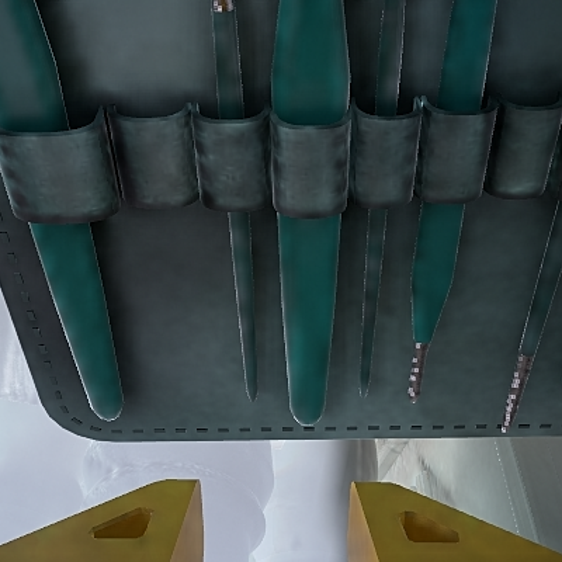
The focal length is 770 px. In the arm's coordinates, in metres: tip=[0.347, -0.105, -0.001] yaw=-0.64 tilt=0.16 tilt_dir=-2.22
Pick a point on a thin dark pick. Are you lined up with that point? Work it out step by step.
Thin dark pick: at (250, 363)
Spot straight below the gripper: (273, 322)
Error right in the picture ≈ -0.004 m
Error up in the picture ≈ -0.007 m
Picture right, in the arm's axes = (cos(yaw), sin(yaw)) = (cos(-0.64), sin(-0.64)) = (0.802, -0.597)
Picture up, in the arm's axes = (-sin(yaw), cos(yaw)) = (0.597, 0.802)
Move = error right * picture right + error up * picture up = -0.004 * (0.802, -0.597) + (-0.007) * (0.597, 0.802) = (-0.007, -0.003) m
Goal = tip + move = (0.347, -0.105) + (-0.007, -0.003) = (0.340, -0.108) m
Length of the move = sqrt((-0.007)^2 + (-0.003)^2) = 0.008 m
Lined up (within 0.02 m)? 0.008 < 0.02, so yes
